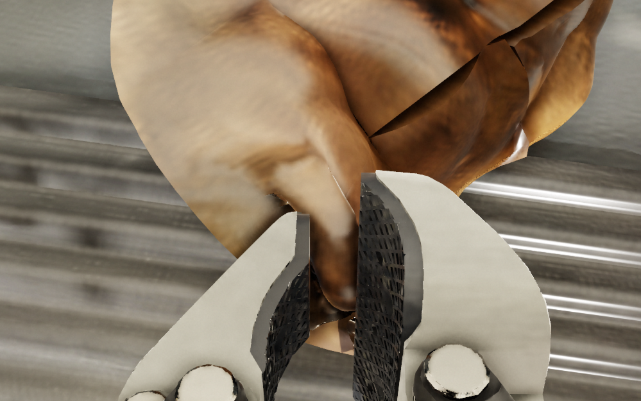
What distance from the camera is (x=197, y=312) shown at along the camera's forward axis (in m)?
0.102

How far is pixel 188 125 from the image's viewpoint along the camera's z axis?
129 mm

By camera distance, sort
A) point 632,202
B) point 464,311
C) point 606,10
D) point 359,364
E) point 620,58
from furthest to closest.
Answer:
point 620,58
point 632,202
point 606,10
point 359,364
point 464,311

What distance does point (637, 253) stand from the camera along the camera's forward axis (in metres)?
0.196

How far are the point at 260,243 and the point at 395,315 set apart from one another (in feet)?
0.094

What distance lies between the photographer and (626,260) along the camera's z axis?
0.648ft

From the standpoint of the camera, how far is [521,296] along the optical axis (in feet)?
0.278

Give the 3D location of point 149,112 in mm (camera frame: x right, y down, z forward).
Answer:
(-34, -18, 129)

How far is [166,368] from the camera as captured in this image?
0.312ft

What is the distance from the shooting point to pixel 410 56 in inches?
5.48

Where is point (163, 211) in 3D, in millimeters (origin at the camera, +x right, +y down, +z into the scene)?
(-49, 3, 199)

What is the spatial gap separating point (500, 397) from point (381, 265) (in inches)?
1.26

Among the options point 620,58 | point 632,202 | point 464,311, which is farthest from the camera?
point 620,58

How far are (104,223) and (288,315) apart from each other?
104mm

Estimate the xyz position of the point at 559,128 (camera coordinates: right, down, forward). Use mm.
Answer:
(80, -24, 215)

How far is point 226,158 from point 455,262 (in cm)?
5.8

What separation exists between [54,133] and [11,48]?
4.0 cm

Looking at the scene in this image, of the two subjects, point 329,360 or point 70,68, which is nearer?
point 329,360

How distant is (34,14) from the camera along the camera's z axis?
0.750ft

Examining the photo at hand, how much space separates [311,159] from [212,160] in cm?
2.0

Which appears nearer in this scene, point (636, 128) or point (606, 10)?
point (606, 10)

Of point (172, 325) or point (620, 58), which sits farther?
point (620, 58)

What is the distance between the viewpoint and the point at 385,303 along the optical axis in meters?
0.104
